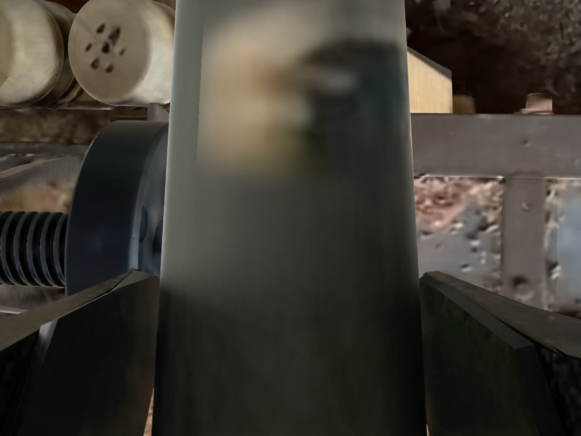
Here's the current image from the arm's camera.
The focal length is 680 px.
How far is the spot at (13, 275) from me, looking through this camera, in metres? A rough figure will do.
About 0.25 m.
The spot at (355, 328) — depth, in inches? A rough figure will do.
About 4 in.
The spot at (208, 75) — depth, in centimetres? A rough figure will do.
About 11 cm.
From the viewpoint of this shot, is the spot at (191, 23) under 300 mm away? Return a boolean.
True
